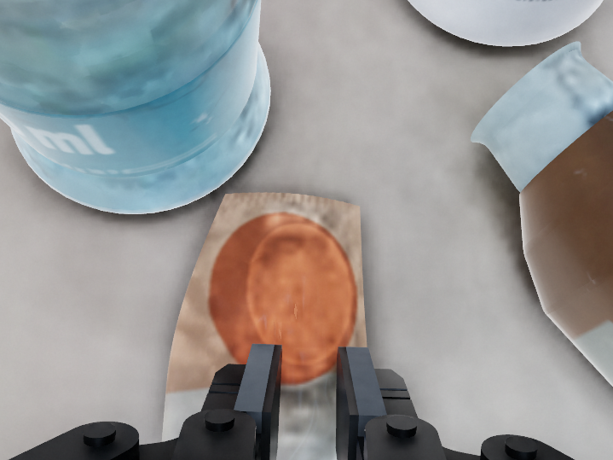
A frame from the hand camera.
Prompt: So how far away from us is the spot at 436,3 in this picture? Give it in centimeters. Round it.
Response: Approx. 19 centimeters.

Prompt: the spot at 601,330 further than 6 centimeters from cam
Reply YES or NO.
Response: YES.

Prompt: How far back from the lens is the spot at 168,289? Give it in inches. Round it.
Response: Approx. 7 inches.

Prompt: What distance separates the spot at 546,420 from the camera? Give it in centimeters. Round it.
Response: Approx. 17 centimeters.

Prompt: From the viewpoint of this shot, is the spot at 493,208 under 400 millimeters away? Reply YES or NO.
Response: YES.

